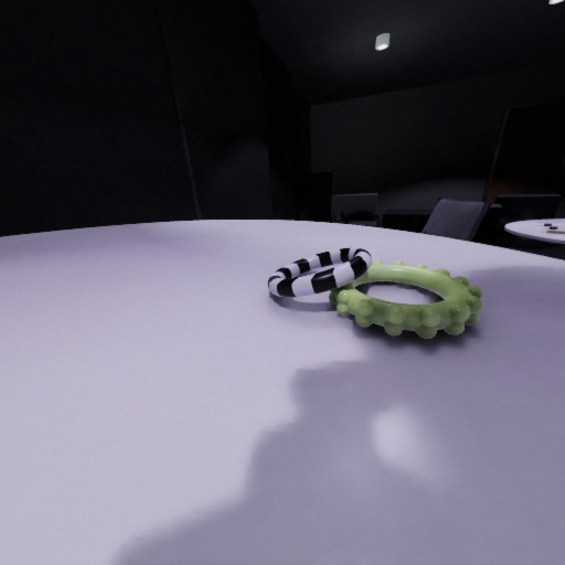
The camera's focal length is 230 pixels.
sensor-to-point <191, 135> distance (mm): 1534
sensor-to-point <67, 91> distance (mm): 921
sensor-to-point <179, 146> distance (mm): 1458
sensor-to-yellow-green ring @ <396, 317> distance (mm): 90
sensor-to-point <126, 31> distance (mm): 1109
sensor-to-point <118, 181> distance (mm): 1130
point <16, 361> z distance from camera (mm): 94
